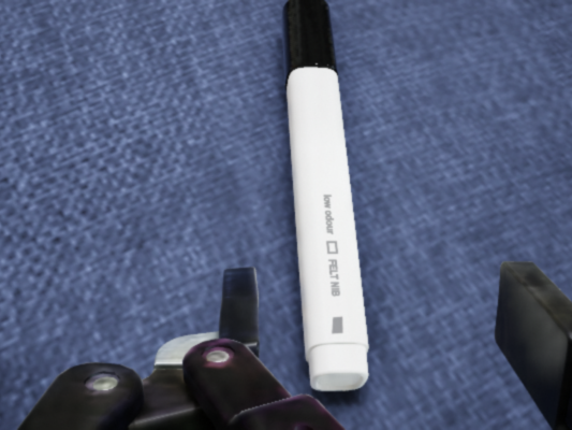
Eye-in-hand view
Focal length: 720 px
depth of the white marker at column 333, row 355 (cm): 19.0
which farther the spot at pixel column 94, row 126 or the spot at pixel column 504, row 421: spot at pixel column 94, row 126
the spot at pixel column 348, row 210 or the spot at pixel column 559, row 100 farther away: spot at pixel column 559, row 100
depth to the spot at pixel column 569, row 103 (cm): 26.4
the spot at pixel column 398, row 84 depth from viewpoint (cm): 26.4
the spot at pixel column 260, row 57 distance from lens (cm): 26.7
